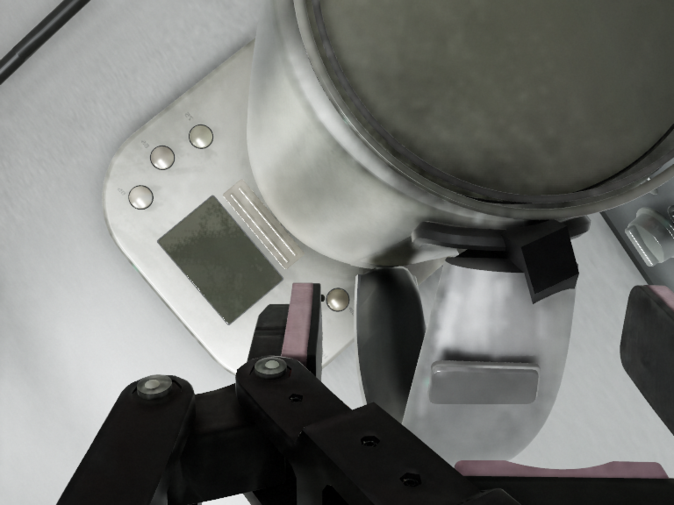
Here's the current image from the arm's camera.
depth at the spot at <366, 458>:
8.9 centimeters
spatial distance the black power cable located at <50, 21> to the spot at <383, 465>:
32.4 centimeters
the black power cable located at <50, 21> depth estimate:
34.0 centimeters
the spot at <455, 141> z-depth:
16.0 centimeters
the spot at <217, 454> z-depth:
11.1 centimeters
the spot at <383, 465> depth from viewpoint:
8.7 centimeters
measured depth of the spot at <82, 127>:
39.7 centimeters
